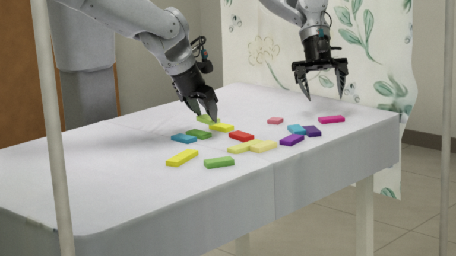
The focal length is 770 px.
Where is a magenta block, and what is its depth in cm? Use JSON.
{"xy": [329, 119], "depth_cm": 190.3}
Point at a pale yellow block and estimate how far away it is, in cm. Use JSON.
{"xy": [257, 146], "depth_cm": 170.7}
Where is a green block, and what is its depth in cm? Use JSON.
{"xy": [222, 162], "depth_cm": 161.9}
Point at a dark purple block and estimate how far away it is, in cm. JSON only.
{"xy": [311, 133], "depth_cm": 179.6}
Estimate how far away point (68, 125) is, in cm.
212.5
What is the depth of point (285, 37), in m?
2.237
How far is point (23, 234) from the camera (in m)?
1.426
